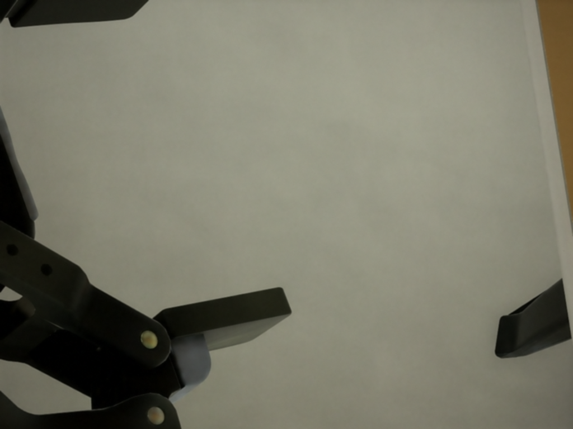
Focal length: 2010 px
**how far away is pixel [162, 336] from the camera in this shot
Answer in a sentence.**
The distance from the camera to pixel [162, 336] comes out to 46.2 cm.

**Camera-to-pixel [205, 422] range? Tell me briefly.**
The distance from the camera to pixel [205, 422] is 93.7 cm.

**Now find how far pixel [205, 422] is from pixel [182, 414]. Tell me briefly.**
From pixel [182, 414] to pixel [205, 422] it is 1.2 cm.

